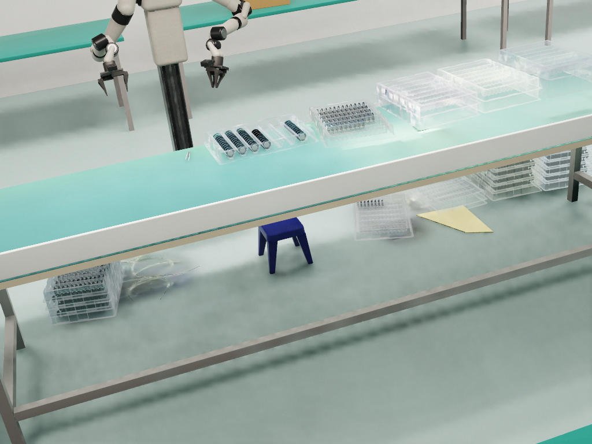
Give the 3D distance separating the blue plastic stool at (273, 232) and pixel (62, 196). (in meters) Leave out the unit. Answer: 1.06
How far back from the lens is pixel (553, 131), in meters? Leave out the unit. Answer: 2.84
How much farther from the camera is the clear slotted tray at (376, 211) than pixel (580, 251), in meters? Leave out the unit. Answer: 0.83
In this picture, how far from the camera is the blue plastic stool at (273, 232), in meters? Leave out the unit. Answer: 3.58
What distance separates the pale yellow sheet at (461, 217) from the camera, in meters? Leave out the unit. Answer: 3.93
